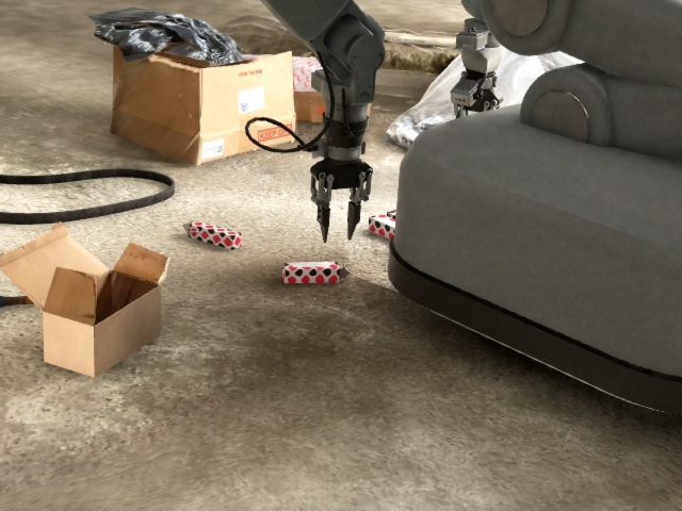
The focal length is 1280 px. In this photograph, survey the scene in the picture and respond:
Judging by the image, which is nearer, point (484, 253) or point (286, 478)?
point (286, 478)

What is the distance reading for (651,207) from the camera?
1.476m

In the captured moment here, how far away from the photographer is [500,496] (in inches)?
54.82

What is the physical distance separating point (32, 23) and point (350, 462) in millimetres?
2314

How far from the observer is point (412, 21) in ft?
12.249

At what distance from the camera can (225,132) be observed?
7.883 ft

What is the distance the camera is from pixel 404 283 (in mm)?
1717

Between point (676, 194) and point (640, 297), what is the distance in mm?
150

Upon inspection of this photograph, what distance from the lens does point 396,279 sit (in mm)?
1735

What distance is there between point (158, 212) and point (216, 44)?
0.467 m

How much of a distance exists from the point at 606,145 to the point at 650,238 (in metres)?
0.269

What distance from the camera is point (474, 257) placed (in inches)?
63.40

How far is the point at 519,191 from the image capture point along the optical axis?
1555mm

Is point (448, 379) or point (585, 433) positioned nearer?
point (585, 433)

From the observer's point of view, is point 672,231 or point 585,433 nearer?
point 672,231

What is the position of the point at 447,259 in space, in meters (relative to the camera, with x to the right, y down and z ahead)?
(0.136, 0.005, 1.647)

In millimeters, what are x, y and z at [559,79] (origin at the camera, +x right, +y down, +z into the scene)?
(289, -233, 1693)
